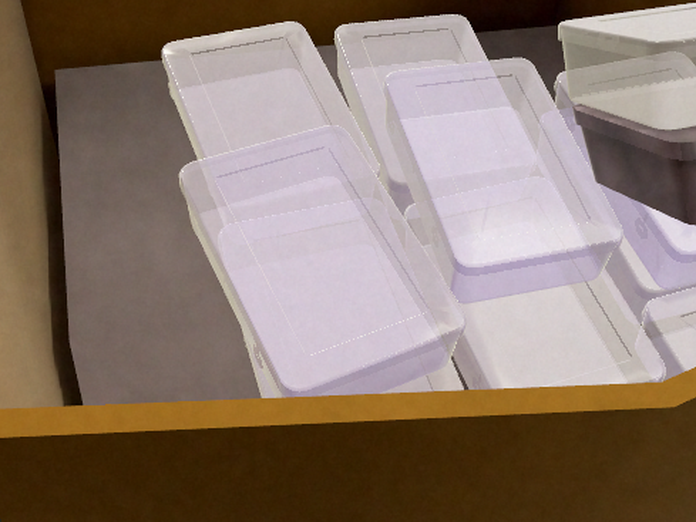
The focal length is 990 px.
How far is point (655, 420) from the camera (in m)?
0.239
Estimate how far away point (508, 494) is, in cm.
26.0
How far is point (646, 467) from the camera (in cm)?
26.1
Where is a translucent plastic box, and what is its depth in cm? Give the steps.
Location: (299, 313)
Endpoints: (232, 306), (406, 221)
Size in the image = √((406 - 232)² + (306 - 221)²) = 194 px
Actual size ≈ 10.2 cm
Distance = focal length × actual size / size in the image = 990 × 10.2 / 194 = 52.1 cm
